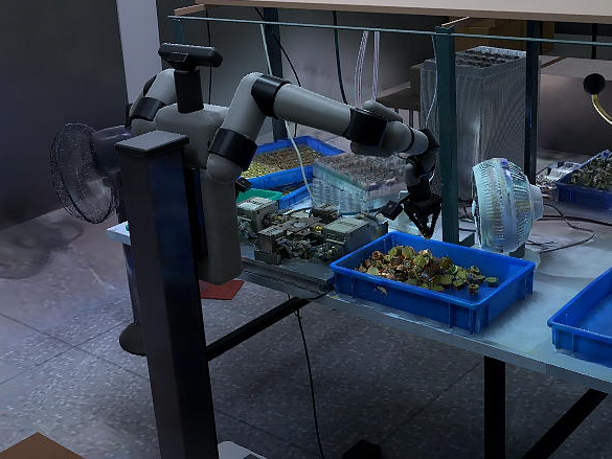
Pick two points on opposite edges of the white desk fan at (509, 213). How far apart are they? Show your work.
Real size ~ 17.8 cm
Edge pixels: (473, 213), (542, 213)
Size in the image = 542 - 473 = 69 px
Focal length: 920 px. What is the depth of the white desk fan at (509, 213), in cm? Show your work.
Distance from the camera = focal length * real size / size in the image = 920 * 17.8 / 69 = 237.3 cm
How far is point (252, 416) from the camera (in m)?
3.185
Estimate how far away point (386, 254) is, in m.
2.518
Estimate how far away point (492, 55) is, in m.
2.981
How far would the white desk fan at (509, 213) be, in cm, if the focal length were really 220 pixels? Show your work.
Distance from the camera = focal length * real size / size in the image = 220 * 17.8 / 69 = 56.8 cm
